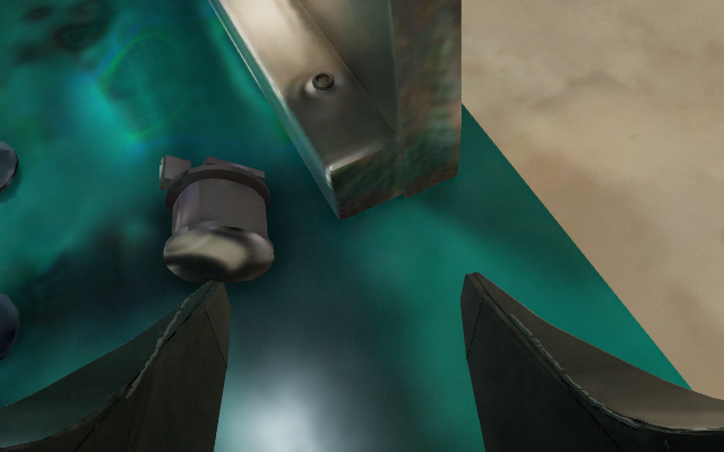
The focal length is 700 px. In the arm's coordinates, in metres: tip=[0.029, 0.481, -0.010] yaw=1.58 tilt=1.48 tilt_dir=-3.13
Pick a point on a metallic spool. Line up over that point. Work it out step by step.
Metallic spool: pixel (200, 211)
Going straight down, the gripper lands at: (362, 385)
Error right in the image ≈ -0.044 m
Error up in the image ≈ 0.043 m
Image right, in the arm's axes = (cos(yaw), sin(yaw)) = (cos(1.58), sin(1.58)) = (-0.009, 1.000)
Image up, in the arm's axes = (-sin(yaw), cos(yaw)) = (-1.000, -0.009)
Move = error right · image right + error up · image up = -0.044 · (-0.009, 1.000) + 0.043 · (-1.000, -0.009) = (-0.043, -0.044) m
Target = tip + move = (0.029, 0.481) + (-0.043, -0.044) = (-0.014, 0.437) m
Length of the move = √((-0.043)² + (-0.044)²) = 0.062 m
Lined up before the move (within 0.02 m)? 0.062 ≥ 0.02, so no
